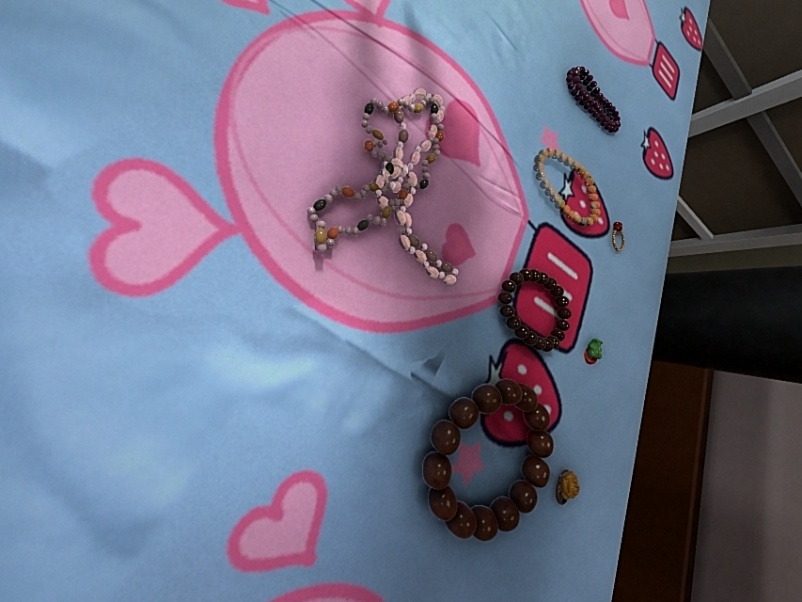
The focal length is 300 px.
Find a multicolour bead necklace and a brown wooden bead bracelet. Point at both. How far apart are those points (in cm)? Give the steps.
Multicolour bead necklace: pixel (331, 234), depth ~ 16.4 cm
Brown wooden bead bracelet: pixel (439, 499), depth ~ 16.8 cm
Difference across the image ~ 16.0 cm
Depth difference = 16.8 - 16.4 = 0.4 cm
Distance = sqrt(difference across the image**2 + depth difference**2) = sqrt(16.0**2 + 0.4**2) = 16.0 cm
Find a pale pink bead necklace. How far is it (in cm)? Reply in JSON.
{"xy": [412, 242], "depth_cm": 18.7}
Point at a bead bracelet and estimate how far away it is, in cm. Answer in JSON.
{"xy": [592, 189], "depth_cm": 26.9}
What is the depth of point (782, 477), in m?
0.890
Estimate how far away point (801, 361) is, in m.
0.298
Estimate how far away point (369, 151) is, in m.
0.185
